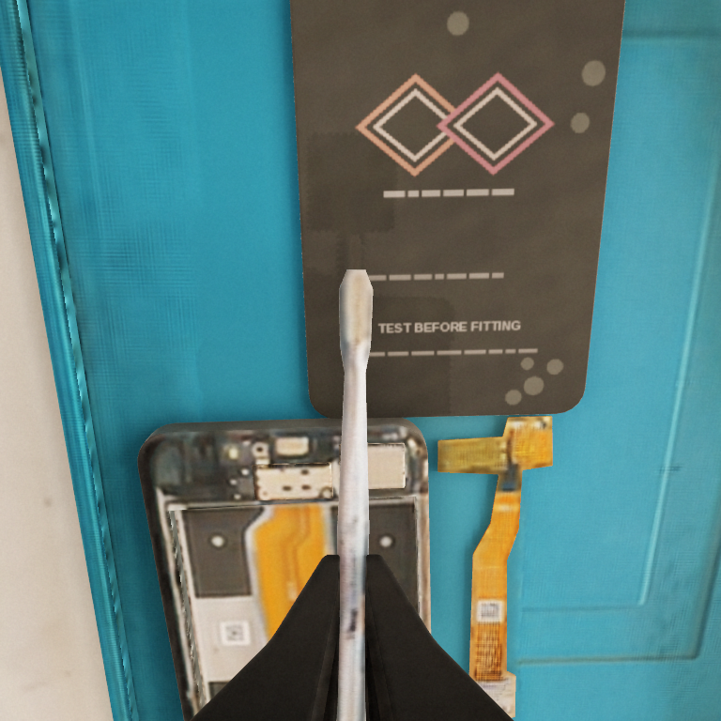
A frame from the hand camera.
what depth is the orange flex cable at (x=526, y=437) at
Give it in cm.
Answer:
14.5 cm.
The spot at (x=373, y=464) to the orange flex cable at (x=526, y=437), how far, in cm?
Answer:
4.1 cm.
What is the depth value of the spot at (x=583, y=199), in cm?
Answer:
12.8 cm.
